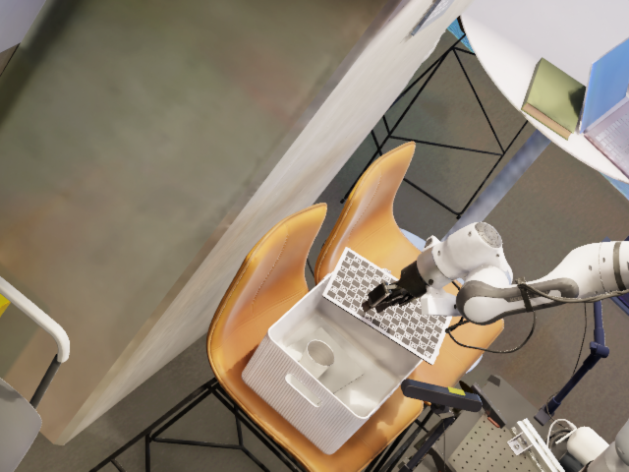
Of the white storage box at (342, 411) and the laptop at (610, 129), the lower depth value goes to the white storage box.
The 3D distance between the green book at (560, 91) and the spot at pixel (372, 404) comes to 1.11 metres.
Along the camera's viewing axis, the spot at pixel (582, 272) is 4.23 metres out.
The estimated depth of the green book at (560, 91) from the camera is 5.25 metres.
